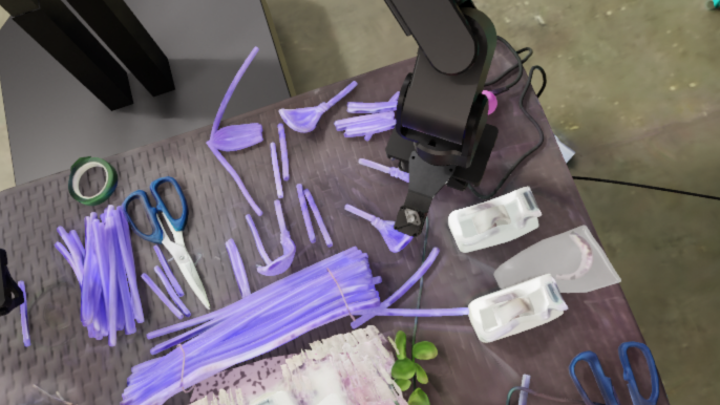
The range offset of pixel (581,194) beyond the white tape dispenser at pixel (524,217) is 29.9 inches.
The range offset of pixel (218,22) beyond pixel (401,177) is 26.0 inches.
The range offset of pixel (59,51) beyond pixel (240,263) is 15.7 inches.
